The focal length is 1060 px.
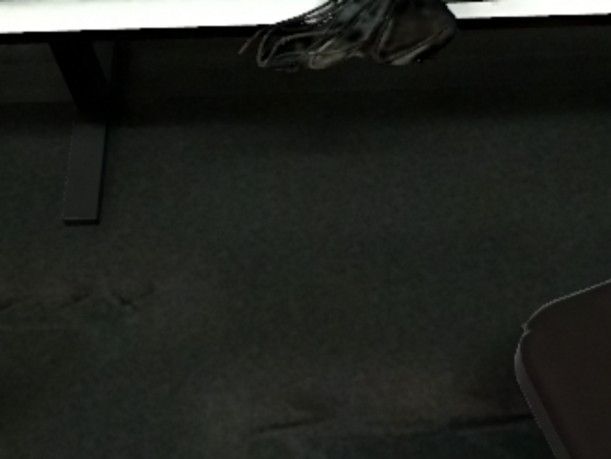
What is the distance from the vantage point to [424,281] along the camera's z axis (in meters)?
2.099

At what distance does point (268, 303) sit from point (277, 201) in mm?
227

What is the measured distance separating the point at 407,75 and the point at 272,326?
653mm

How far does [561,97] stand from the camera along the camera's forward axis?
89.40 inches

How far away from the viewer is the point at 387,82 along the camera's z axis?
2320 mm

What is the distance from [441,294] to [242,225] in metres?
0.429

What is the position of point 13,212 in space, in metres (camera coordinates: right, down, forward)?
(-0.598, -0.038, 2.225)

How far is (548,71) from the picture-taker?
7.572 ft

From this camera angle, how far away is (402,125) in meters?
2.263

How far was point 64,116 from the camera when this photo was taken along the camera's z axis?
7.628 ft

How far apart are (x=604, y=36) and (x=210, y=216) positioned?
3.201 feet

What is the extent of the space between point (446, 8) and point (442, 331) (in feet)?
2.634

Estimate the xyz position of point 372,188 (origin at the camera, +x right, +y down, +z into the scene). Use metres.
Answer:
(0.142, -0.087, 2.199)

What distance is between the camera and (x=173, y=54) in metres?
2.387

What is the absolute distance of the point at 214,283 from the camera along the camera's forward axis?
212.6cm

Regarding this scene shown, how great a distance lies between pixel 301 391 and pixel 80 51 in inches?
31.35

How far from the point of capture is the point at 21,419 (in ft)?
6.655

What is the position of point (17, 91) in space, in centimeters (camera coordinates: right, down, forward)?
(-63.3, -30.7, 236.6)
